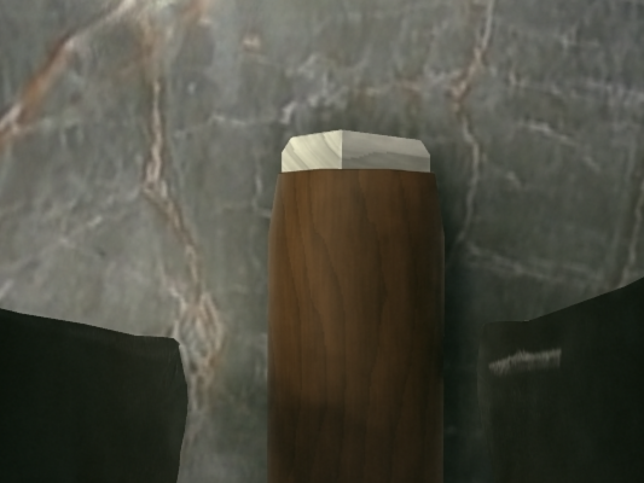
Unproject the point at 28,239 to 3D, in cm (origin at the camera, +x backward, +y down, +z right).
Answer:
(-13.4, 0.0, -5.4)

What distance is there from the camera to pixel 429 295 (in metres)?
0.11

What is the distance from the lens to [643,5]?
12.5cm

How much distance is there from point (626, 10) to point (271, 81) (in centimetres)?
6.4

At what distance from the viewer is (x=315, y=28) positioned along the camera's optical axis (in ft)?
0.42

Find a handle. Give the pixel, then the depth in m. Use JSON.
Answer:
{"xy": [364, 263], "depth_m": 0.102}

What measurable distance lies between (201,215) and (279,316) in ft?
0.10

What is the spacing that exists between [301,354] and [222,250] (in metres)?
0.03

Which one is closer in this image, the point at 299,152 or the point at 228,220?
the point at 299,152

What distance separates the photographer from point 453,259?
0.420 ft

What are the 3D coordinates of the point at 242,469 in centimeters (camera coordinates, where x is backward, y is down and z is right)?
(-13.1, 4.1, -1.5)

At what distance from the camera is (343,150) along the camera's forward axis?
104 millimetres

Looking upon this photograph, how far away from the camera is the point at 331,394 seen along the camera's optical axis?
0.10 m

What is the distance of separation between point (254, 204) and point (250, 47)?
1.11 inches

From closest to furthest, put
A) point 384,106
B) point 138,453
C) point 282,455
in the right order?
point 138,453, point 282,455, point 384,106

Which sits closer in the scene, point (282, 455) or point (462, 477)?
point (282, 455)

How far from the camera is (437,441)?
10.8 centimetres

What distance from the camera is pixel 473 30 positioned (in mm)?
127
